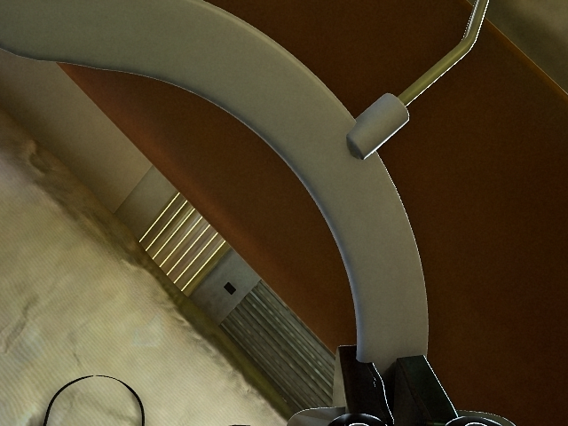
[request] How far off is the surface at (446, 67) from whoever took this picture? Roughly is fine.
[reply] The surface at (446, 67) sits about 6 inches away.
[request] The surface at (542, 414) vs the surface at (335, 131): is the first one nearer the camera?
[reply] No
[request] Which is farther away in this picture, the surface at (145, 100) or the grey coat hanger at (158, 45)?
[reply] The more distant is the surface at (145, 100).
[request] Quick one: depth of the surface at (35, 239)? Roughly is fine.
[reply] It's about 46 inches away.
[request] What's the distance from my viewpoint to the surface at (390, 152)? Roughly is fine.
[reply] Around 8 inches.
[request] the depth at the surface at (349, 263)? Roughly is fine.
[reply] Somewhere near 6 inches.
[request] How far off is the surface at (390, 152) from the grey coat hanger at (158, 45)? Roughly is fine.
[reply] About 3 inches, straight-line.
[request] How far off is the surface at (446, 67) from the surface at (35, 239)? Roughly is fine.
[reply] It's about 43 inches.
